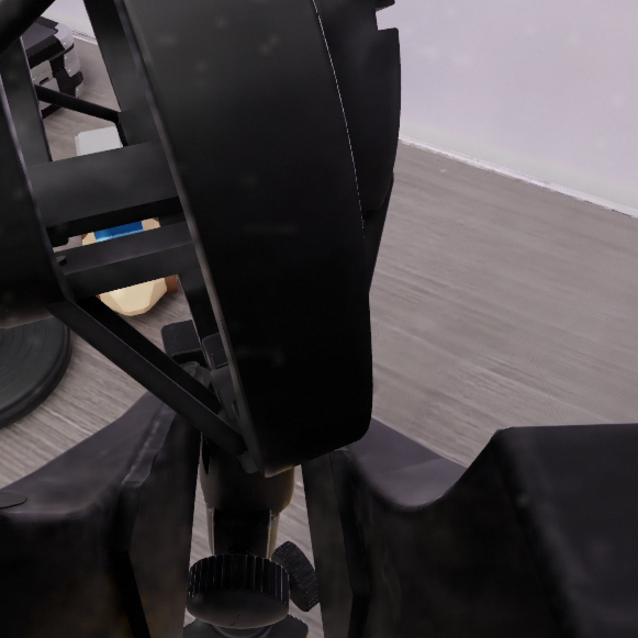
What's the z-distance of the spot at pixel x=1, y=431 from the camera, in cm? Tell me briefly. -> The depth of the spot at pixel x=1, y=431 is 40.0 cm.
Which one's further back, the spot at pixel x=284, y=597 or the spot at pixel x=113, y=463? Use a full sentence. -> When the spot at pixel x=284, y=597 and the spot at pixel x=113, y=463 are compared by camera distance, the farther is the spot at pixel x=284, y=597.
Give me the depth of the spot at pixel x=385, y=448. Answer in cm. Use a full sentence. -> The spot at pixel x=385, y=448 lies at roughly 9.3 cm from the camera.
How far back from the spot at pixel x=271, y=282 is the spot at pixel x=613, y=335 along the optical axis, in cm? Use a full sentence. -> Relative to the camera, the spot at pixel x=613, y=335 is deeper than the spot at pixel x=271, y=282 by 43.2 cm.
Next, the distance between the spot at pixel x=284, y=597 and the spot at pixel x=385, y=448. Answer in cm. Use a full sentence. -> Taking depth into account, the spot at pixel x=284, y=597 and the spot at pixel x=385, y=448 are 6.4 cm apart.
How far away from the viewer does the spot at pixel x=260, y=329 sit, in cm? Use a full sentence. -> The spot at pixel x=260, y=329 has a depth from the camera of 3.9 cm.
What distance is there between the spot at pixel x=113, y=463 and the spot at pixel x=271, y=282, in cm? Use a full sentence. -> The distance from the spot at pixel x=113, y=463 to the spot at pixel x=271, y=282 is 5.7 cm.
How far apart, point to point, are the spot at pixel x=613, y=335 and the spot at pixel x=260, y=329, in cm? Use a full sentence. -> Taking depth into account, the spot at pixel x=613, y=335 and the spot at pixel x=260, y=329 are 47.6 cm apart.
